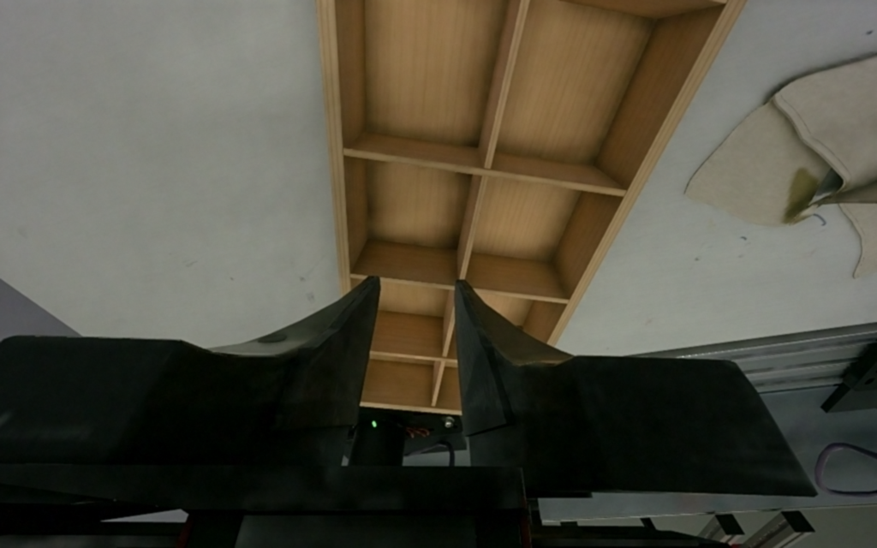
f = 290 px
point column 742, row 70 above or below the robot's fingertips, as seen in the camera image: Above
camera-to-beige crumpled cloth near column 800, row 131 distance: 7 inches
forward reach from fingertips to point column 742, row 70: 4 inches
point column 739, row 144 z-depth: 7 inches
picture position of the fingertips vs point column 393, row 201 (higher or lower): Lower
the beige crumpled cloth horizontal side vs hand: Right
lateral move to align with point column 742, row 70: Right: 7 inches
